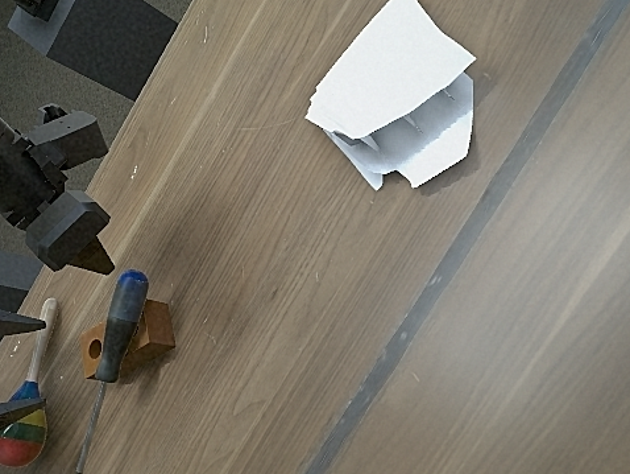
Roughly how far is the surface at 469,263 from the surface at 338,309 in the actual scene? Measure in metres.
Answer:
0.126 m
What's the additional depth of the surface at 190,122 compared with the surface at 338,309? Measure in metres.
Answer:
0.168 m
How far back from the lens is the surface at 91,87? Measure in metres.
Answer:
2.445 m
Is the surface at 502,12 more than 0.39 m from where the picture was taken? (Y/N)
Answer:
Y
distance camera the surface at 469,263
Measure in metres.
Answer:
0.570 m
Tell me how far into the scene the surface at 403,325 sits, measured from the camera. Measure in metres.
Answer:
0.590 m
What's the z-distance of the surface at 323,421 from the camera? Measure in metres.
Answer:
0.611 m
Taking depth into account, what's the distance between the surface at 502,12 and the surface at 91,87? Measure in metres.
Answer:
2.082 m
